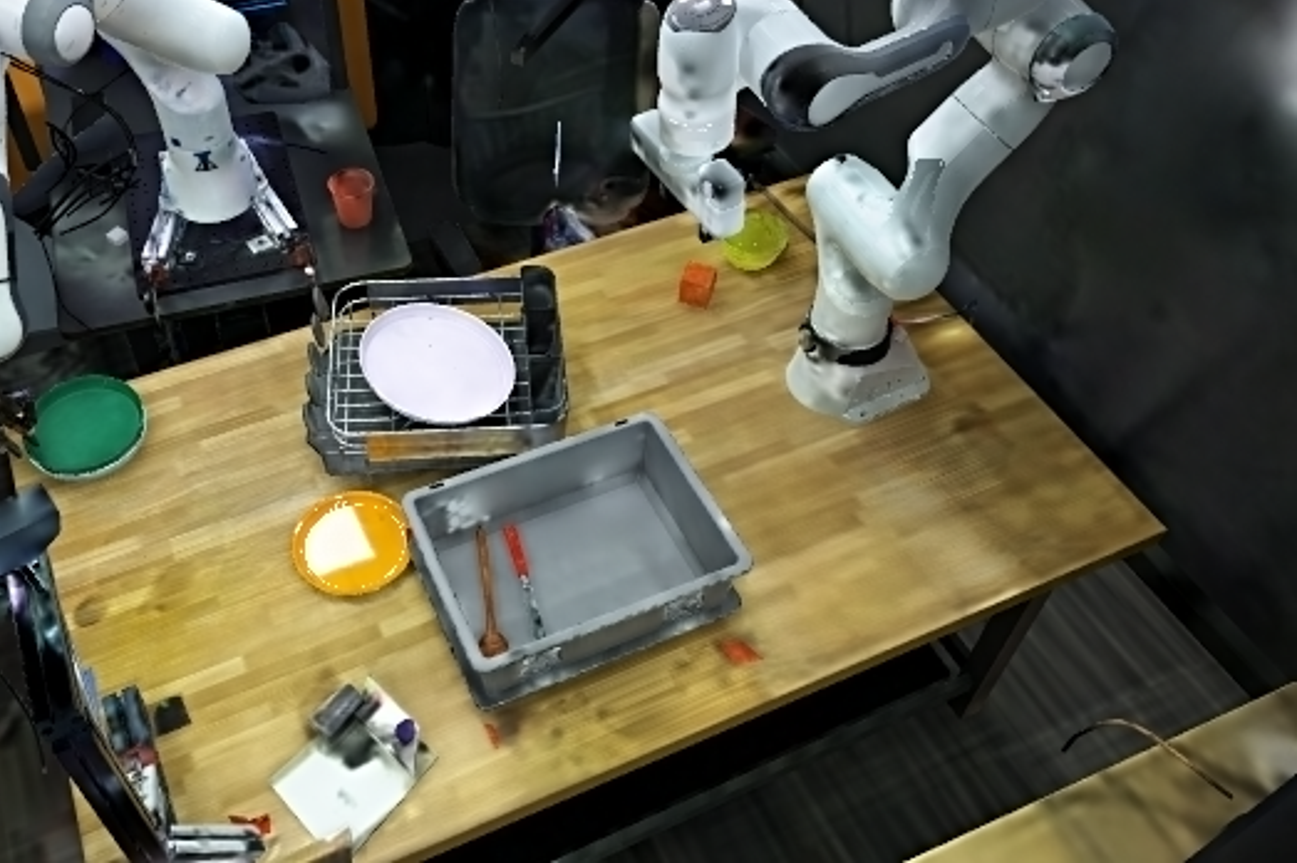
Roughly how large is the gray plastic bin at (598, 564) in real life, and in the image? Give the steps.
Physical size ≈ 40.9 cm
Endpoints: (434, 607), (711, 497)
Apparent size = √((711 - 434)² + (607 - 497)²) = 298 px
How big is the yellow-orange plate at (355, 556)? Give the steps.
Physical size ≈ 16.4 cm
Endpoints: (293, 543), (406, 543)
Apparent size = 406 - 293 = 113 px
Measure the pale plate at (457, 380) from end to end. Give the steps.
Physical size ≈ 24.2 cm
Endpoints: (359, 363), (512, 363)
Apparent size = 512 - 359 = 153 px
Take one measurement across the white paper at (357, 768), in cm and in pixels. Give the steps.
Physical size ≈ 18.2 cm
Endpoints: (303, 825), (409, 714)
Apparent size = √((409 - 303)² + (825 - 714)²) = 153 px
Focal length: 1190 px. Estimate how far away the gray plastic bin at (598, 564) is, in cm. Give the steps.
Distance = focal length · physical size / apparent size = 1190 · 40.9 / 298 = 163.3 cm
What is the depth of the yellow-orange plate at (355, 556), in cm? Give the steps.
Distance = focal length · physical size / apparent size = 1190 · 16.4 / 113 = 172.7 cm
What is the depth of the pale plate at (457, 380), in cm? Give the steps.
Distance = focal length · physical size / apparent size = 1190 · 24.2 / 153 = 188.2 cm
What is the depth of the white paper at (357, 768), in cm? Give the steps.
Distance = focal length · physical size / apparent size = 1190 · 18.2 / 153 = 141.6 cm
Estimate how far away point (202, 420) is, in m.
1.89
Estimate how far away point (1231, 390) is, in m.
1.69
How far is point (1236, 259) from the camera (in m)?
1.61
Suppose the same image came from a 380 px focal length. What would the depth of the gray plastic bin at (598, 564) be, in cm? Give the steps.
Distance = focal length · physical size / apparent size = 380 · 40.9 / 298 = 52.2 cm
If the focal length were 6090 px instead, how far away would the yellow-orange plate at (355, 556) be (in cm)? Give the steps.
Distance = focal length · physical size / apparent size = 6090 · 16.4 / 113 = 883.9 cm
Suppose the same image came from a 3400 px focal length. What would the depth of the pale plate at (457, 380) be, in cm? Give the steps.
Distance = focal length · physical size / apparent size = 3400 · 24.2 / 153 = 537.8 cm
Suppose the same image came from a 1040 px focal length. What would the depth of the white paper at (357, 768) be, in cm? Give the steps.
Distance = focal length · physical size / apparent size = 1040 · 18.2 / 153 = 123.7 cm
